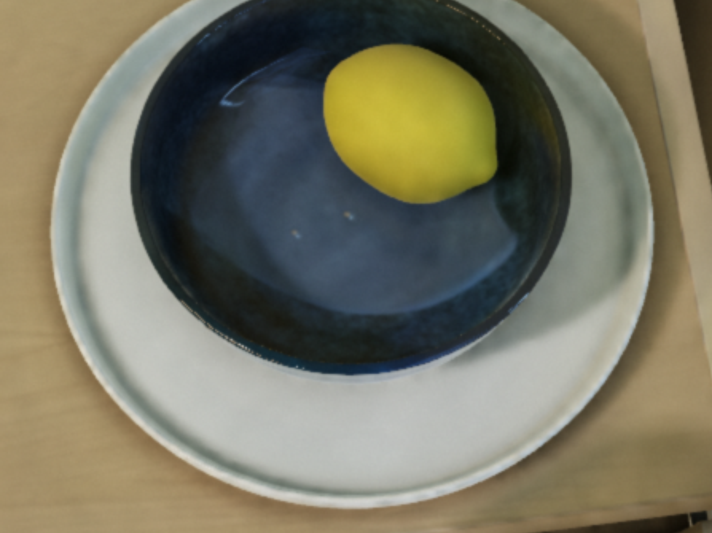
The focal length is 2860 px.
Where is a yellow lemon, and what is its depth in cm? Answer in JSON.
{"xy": [424, 158], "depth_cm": 121.7}
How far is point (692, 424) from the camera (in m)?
1.247
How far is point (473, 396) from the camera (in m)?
1.242
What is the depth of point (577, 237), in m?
1.273
